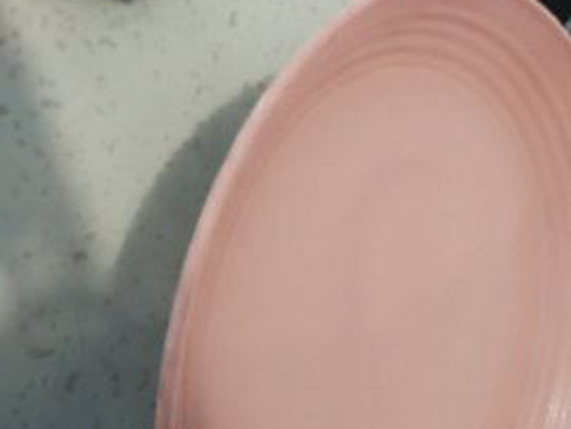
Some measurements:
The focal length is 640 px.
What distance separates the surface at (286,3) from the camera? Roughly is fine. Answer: 22 cm
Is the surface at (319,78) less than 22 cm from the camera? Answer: yep
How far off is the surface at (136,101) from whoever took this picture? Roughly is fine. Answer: 18 cm
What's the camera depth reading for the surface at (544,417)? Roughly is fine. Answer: 25 cm
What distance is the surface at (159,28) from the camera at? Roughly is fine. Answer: 18 cm
